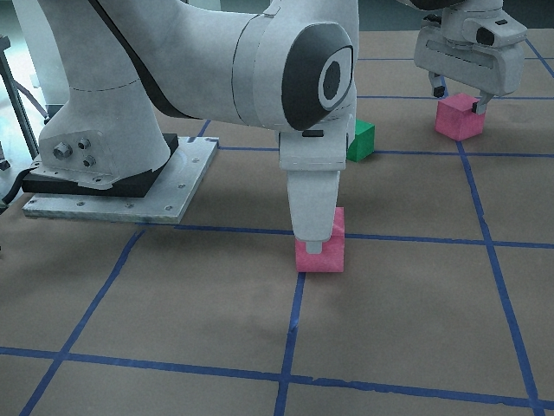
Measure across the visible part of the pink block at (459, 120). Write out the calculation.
True size ≈ 9.2 cm
Endpoints: (456, 141), (464, 93)
Size in pixels = √((464 - 456)² + (141 - 93)²) = 49 px
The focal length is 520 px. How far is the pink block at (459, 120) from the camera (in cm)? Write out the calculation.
Depth = focal length · true size / size in pixels = 520 · 9.2 / 49 = 97.6 cm
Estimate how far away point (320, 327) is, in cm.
57.5
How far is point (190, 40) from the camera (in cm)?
42.9
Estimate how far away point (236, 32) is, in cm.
41.6
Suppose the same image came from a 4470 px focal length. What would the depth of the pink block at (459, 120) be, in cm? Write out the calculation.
Depth = focal length · true size / size in pixels = 4470 · 9.2 / 49 = 839.3 cm
